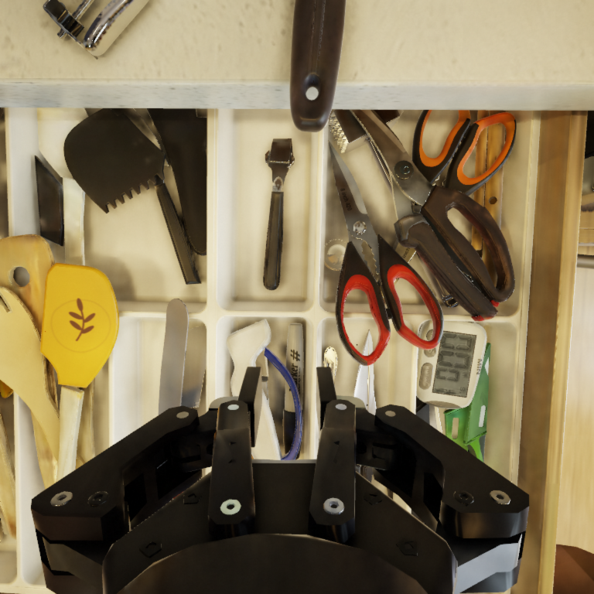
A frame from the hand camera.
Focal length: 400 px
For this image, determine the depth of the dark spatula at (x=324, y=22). About 22.6 centimeters.
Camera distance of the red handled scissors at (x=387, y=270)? About 35.8 centimeters.
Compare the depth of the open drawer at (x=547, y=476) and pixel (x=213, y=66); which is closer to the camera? Pixel (x=213, y=66).
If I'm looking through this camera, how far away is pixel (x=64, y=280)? About 35.2 centimeters.
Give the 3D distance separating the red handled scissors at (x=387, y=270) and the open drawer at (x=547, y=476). About 21.4 centimeters.
